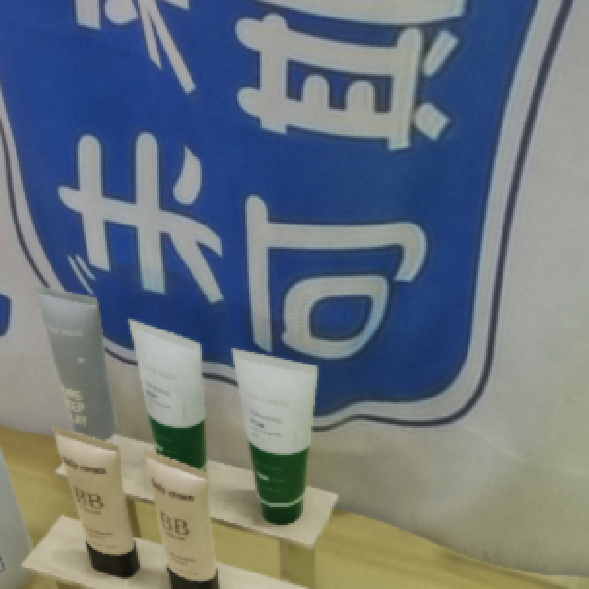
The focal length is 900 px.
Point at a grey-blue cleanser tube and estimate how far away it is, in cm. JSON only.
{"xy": [74, 315], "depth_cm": 55.7}
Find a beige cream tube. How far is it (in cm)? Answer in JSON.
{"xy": [102, 465], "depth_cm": 54.2}
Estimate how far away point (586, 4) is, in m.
0.465
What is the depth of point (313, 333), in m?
0.620
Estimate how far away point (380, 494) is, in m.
0.740
